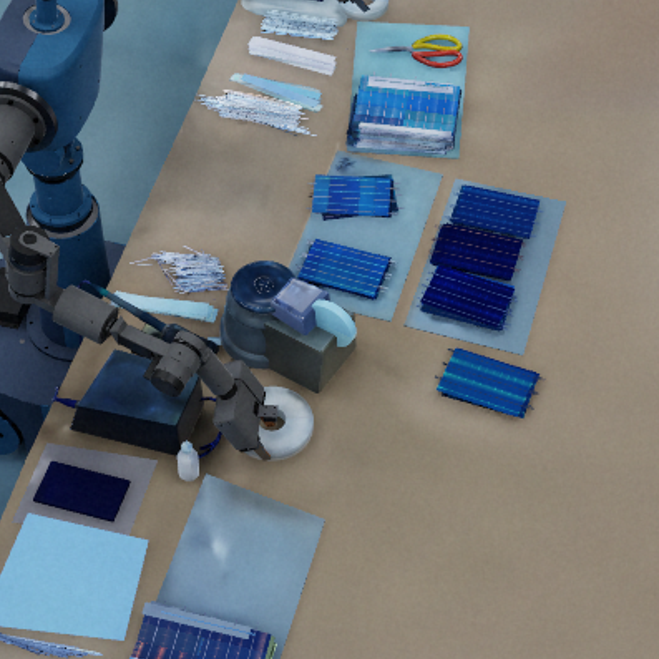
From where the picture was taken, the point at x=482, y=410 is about 3.13 meters away.
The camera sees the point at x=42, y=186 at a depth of 3.45 meters.
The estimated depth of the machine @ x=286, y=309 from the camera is 3.06 meters.
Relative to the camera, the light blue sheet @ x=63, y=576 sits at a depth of 2.88 meters.
